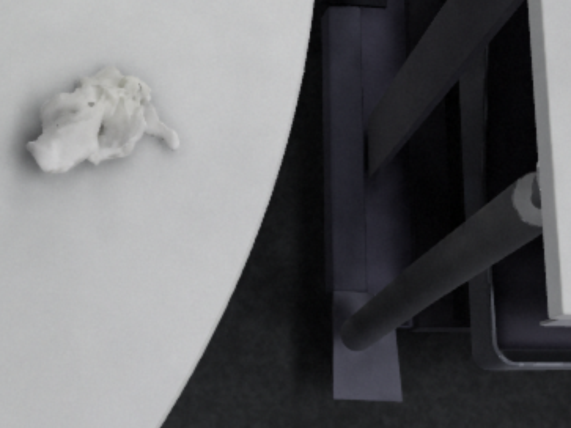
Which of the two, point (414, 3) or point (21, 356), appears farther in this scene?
point (414, 3)

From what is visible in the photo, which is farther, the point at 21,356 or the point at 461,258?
the point at 461,258

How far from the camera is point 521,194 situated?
703mm

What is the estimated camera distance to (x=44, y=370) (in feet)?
1.901

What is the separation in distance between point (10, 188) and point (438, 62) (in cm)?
54.2

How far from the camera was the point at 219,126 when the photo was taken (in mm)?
625

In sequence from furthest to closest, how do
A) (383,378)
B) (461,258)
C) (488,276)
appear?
1. (383,378)
2. (488,276)
3. (461,258)

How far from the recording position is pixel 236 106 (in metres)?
0.629

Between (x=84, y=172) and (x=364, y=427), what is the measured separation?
79.2 centimetres

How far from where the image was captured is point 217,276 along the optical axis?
60.5 centimetres

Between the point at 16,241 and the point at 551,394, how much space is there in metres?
0.925

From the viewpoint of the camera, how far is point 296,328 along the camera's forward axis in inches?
52.73

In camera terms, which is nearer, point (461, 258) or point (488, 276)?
point (461, 258)

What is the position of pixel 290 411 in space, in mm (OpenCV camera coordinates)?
(5, 232, 1313)

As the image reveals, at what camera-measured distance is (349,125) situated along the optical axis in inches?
52.06

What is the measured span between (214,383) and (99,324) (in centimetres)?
73.3

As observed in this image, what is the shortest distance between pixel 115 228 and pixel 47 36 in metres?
0.117

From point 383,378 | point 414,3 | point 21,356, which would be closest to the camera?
point 21,356

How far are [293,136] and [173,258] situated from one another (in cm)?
80.8

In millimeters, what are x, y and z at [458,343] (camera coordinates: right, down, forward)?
(211, 158, 1364)

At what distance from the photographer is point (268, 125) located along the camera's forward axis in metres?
0.629

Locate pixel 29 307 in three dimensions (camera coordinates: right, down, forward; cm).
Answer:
(-13.5, 4.9, 58.5)

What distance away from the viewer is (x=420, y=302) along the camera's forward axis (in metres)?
0.970
